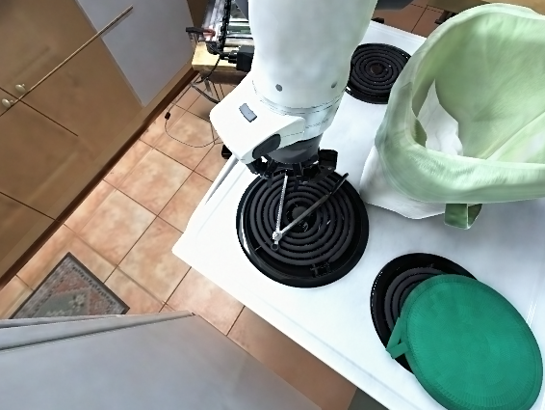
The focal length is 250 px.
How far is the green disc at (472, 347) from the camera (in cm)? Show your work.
Physical size: about 18.8 cm
Edge pixels: (428, 393), (513, 306)
Size in the image = sqrt((513 - 428)^2 + (393 - 306)^2) = 122 px
Depth = focal length * physical size / size in the image = 250 * 18.8 / 122 = 38.5 cm
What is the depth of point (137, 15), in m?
1.283
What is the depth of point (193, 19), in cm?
161.7
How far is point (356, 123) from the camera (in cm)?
53.8
